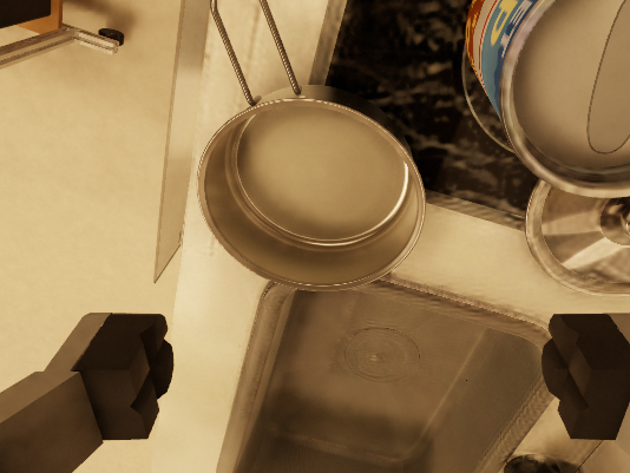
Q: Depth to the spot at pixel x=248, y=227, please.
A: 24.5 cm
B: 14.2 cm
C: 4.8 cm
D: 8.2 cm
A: A: 24.5 cm
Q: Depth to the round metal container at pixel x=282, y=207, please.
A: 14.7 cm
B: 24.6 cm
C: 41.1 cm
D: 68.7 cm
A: B: 24.6 cm
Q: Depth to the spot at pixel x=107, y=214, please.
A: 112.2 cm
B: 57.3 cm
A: A: 112.2 cm
